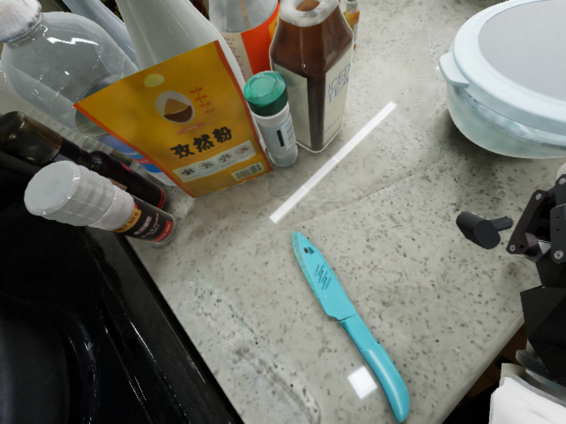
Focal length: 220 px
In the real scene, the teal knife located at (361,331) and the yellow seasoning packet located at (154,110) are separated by 0.278 m, point to point.
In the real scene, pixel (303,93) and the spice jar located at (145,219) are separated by 0.214 m, point to point.
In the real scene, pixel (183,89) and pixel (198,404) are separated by 0.272 m, point to point.
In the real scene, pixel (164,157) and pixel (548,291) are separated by 0.323 m, point to point.
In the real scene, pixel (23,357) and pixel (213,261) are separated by 0.163 m, point to point.
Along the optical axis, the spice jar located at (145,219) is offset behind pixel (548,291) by 0.106 m.
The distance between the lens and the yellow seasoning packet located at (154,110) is 0.185 m.
